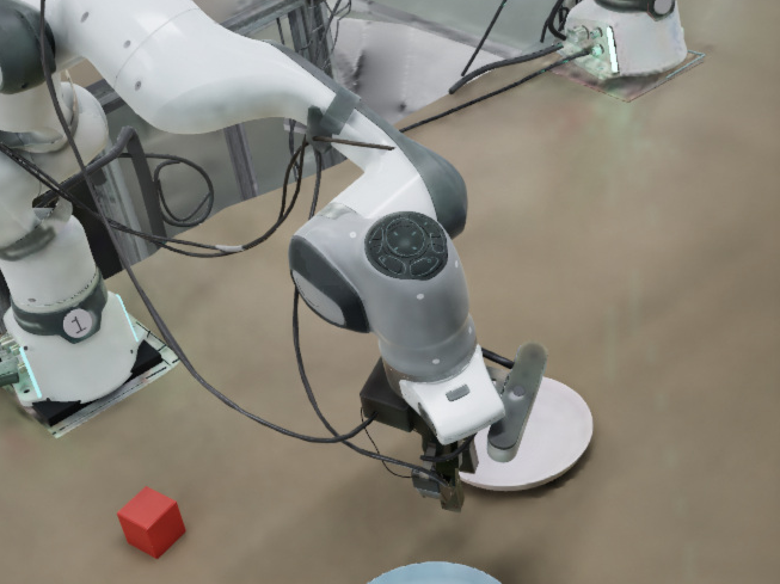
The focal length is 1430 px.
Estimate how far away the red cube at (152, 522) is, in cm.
159.4
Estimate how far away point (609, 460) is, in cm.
159.5
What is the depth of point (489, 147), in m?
2.173
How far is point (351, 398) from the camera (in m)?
1.762
